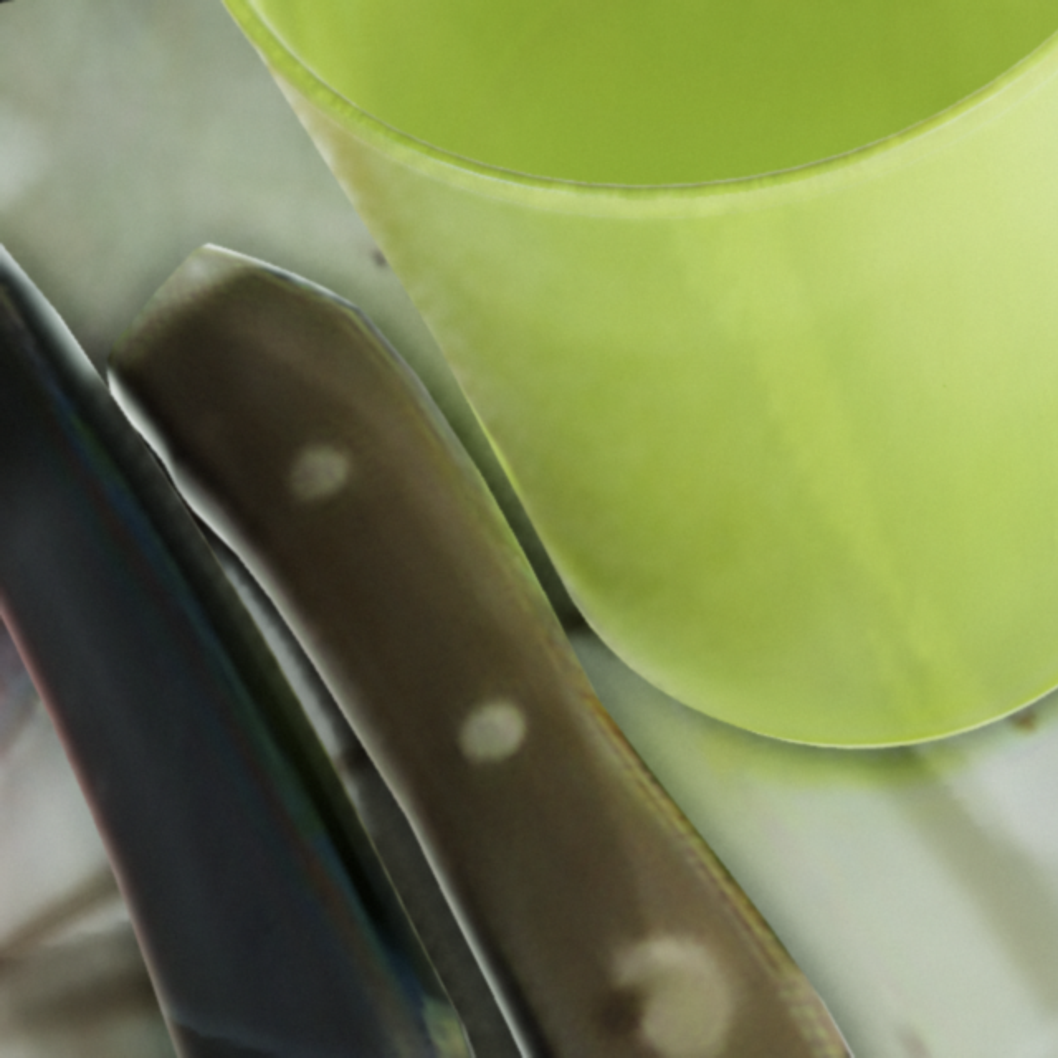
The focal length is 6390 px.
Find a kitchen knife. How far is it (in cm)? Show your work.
Pixel: (318, 422)
Opposite edges: (368, 754), (561, 629)
Apparent span = √((561 − 368)² + (754 − 629)²) = 230 px
Real span ≈ 2.3 cm
Distance = focal length × real span ÷ apparent span = 6390 × 2.3 ÷ 230 = 63.9 cm
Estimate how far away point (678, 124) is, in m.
0.652
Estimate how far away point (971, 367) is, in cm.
56.4
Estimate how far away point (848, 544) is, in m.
0.590
